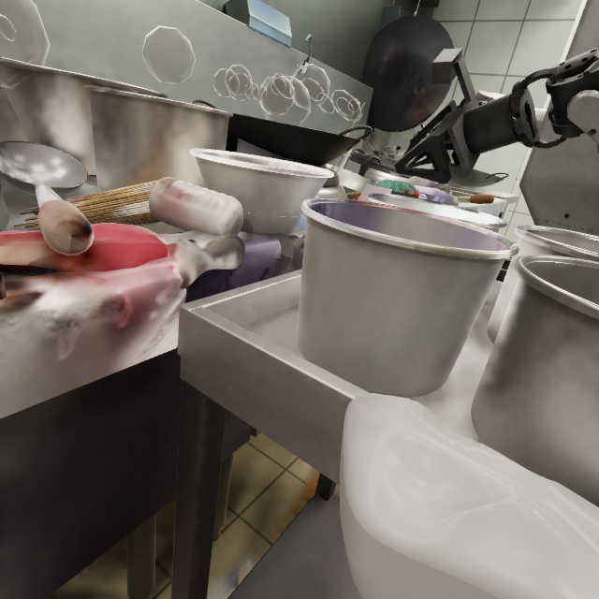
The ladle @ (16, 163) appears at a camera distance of 57.3 cm.
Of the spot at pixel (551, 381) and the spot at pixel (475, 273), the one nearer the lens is the spot at pixel (551, 381).
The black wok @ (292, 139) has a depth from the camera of 78.1 cm.
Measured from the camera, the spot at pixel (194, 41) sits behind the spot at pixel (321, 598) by 63.7 cm.
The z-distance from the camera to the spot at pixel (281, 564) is 62.8 cm.
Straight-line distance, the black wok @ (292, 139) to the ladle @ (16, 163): 47.9 cm.
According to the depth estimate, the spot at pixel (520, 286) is 22.8 cm from the camera.
